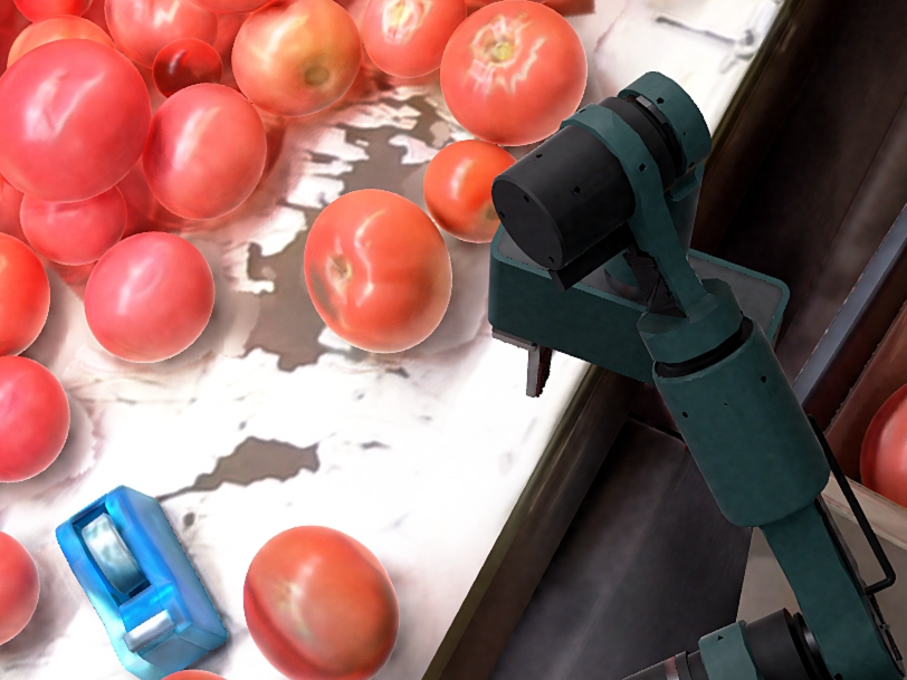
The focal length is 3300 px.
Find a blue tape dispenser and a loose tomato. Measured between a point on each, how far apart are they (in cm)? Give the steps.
Blue tape dispenser: at (145, 619), depth: about 191.8 cm
Loose tomato: at (496, 60), depth: about 194.6 cm
Gap across the image: about 38.7 cm
Depth gap = 194.6 - 191.8 = 2.8 cm
Total distance = sqrt(gap across the image^2 + depth gap^2) = sqrt(38.7^2 + 2.8^2) = 38.8 cm
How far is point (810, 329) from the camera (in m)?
2.276
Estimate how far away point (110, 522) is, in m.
1.937
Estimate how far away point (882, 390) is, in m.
1.918
